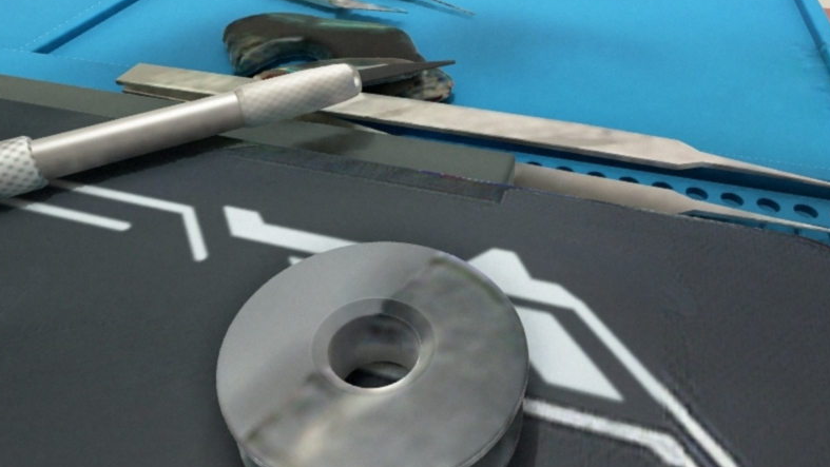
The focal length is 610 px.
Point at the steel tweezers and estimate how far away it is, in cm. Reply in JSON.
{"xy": [653, 154], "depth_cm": 10.9}
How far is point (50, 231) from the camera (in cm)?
8.7
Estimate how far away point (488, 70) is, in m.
0.161
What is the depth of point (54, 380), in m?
0.068
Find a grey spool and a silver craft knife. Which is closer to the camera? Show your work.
Grey spool: pixel (392, 292), depth ≈ 6.4 cm
Silver craft knife: pixel (43, 158), depth ≈ 9.2 cm
Compare the depths: 6.4 < 9.2
Closer: grey spool
